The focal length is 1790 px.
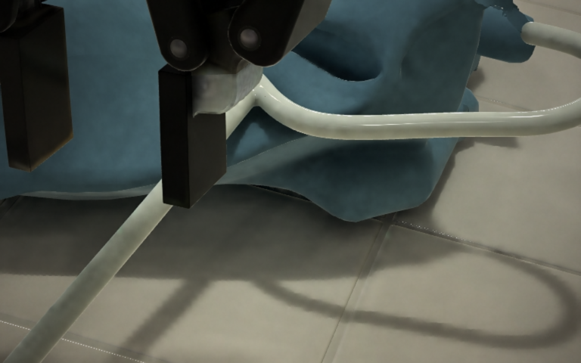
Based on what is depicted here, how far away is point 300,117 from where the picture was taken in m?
0.516

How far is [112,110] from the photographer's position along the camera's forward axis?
0.525 metres

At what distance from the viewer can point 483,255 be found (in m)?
0.580

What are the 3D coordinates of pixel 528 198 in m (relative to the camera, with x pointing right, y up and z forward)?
(0.082, -0.006, 0.620)

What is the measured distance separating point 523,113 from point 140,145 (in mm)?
111

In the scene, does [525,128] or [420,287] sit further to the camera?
[420,287]

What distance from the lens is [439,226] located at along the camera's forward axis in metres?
0.592

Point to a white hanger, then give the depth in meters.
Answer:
(268, 95), 0.525 meters

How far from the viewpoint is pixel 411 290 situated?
55.4 cm

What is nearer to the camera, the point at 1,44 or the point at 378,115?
the point at 1,44

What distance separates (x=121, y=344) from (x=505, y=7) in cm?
15.7

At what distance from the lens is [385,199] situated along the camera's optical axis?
571 millimetres

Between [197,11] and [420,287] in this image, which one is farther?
[420,287]

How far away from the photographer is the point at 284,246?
0.564 meters

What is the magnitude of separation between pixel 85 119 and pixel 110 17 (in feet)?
0.117

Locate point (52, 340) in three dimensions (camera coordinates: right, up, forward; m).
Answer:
(-0.059, -0.039, 0.444)

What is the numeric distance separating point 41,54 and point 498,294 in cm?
18.4

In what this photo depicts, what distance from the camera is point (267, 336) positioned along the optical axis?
518 millimetres
